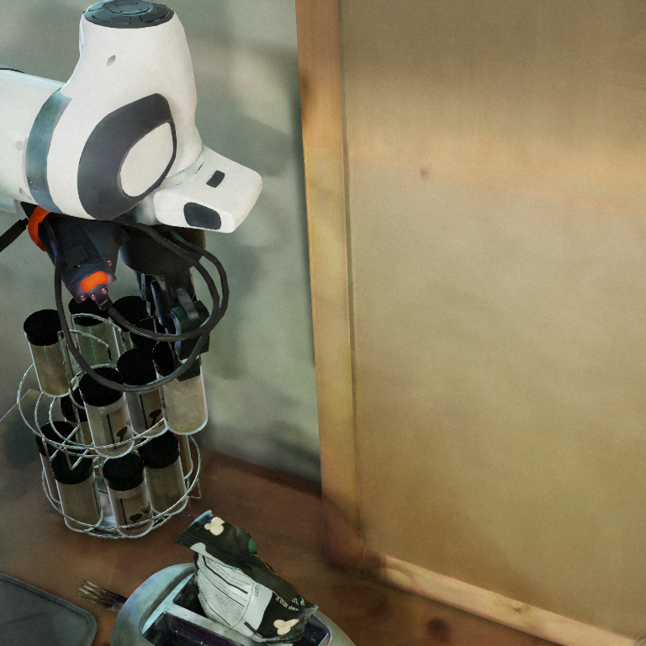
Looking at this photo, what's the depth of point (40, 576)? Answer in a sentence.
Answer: From the viewpoint of this photo, point (40, 576) is 1.67 meters away.
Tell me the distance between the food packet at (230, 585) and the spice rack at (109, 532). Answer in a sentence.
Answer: Measured in 3D, the distance from the food packet at (230, 585) to the spice rack at (109, 532) is 0.41 meters.
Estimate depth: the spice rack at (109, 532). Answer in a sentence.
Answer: The spice rack at (109, 532) lies at roughly 1.71 meters from the camera.
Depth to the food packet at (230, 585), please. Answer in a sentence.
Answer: Seen from the camera, the food packet at (230, 585) lies at a depth of 1.33 meters.
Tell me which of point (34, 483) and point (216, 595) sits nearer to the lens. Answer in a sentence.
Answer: Of the two, point (34, 483) and point (216, 595), the one nearest the camera is point (216, 595).
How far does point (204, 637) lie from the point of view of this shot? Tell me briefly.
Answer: The range from the camera to point (204, 637) is 1.38 meters.
